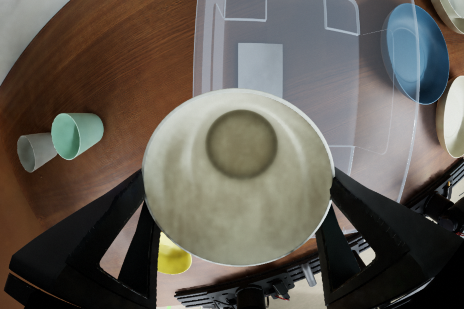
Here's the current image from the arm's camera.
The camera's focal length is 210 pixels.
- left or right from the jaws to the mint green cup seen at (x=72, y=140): left
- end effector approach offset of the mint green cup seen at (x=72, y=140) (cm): 17.2
